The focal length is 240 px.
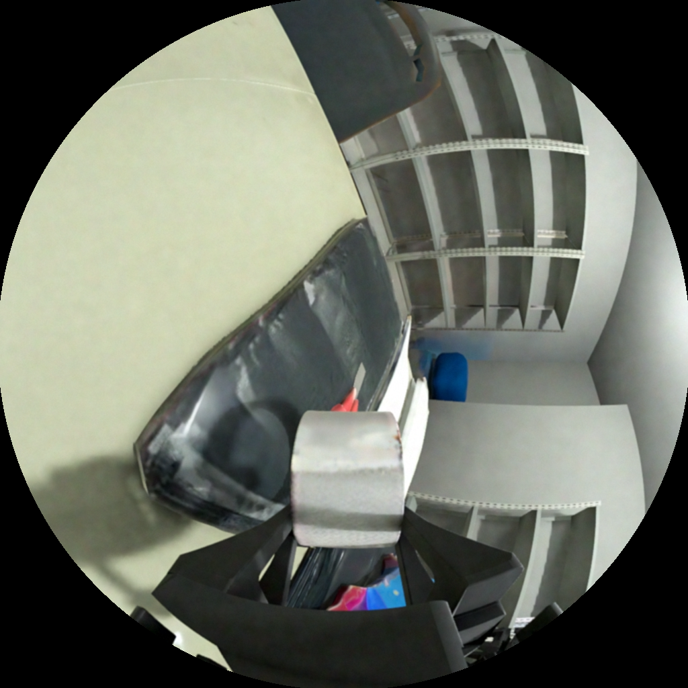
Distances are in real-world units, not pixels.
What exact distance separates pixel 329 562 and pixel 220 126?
46.3cm

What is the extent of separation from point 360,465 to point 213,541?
14.7cm

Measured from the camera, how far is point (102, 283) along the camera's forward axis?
0.244 feet

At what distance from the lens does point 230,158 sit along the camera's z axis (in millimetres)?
132

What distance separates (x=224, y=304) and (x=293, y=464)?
0.368 feet

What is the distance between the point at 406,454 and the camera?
442mm

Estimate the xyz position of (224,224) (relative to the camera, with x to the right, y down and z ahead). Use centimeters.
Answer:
(-8.5, -8.5, 13.9)

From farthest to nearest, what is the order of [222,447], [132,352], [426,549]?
[222,447] → [132,352] → [426,549]

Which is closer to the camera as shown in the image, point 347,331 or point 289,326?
point 289,326

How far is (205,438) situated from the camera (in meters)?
0.114

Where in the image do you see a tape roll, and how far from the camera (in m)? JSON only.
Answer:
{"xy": [334, 500], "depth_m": 0.084}

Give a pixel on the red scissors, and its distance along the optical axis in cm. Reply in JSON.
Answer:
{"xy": [352, 406], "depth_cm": 25.8}

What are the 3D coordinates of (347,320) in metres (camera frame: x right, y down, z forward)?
(0.004, -0.025, 0.253)

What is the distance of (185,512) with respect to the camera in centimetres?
9.5

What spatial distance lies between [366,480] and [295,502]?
0.104ft

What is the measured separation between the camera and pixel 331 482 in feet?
0.288

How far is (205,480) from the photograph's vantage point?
0.359 ft

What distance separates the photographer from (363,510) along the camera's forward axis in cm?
8.3

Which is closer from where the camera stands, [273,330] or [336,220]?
[273,330]
